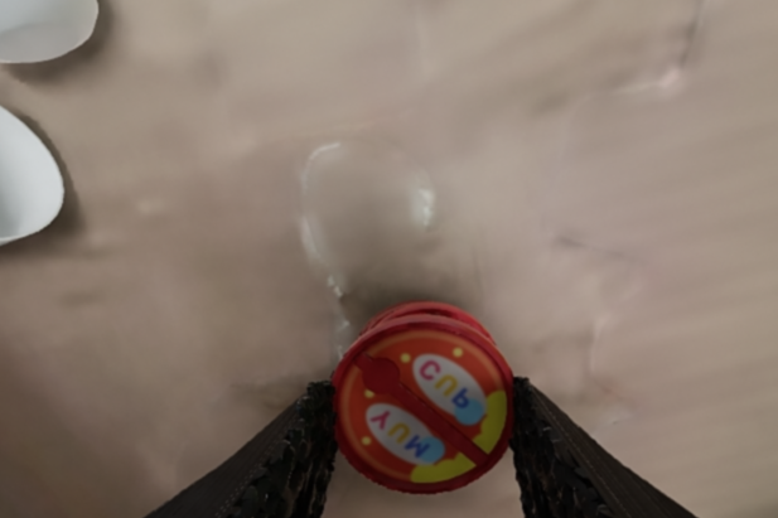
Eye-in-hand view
Any idea how wide the red lid at column 418, row 397 is?
Answer:
About 47 millimeters.
